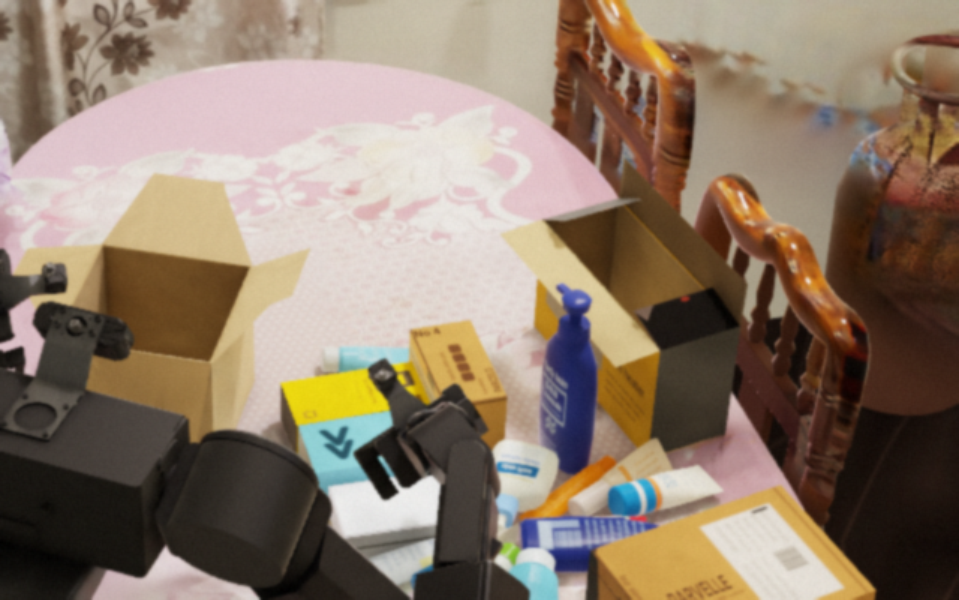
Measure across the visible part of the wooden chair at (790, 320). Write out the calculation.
Real span ≈ 39.0 cm
Endpoints: (761, 201), (834, 493)
Apparent span = √((834 - 761)² + (493 - 201)²) = 301 px
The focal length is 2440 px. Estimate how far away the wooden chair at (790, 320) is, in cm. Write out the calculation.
Distance = focal length × real span / apparent span = 2440 × 39.0 / 301 = 316.1 cm
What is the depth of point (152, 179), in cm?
308.4
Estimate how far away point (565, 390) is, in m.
2.95
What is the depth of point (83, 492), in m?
2.25
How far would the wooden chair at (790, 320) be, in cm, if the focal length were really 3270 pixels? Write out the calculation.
Distance = focal length × real span / apparent span = 3270 × 39.0 / 301 = 423.7 cm
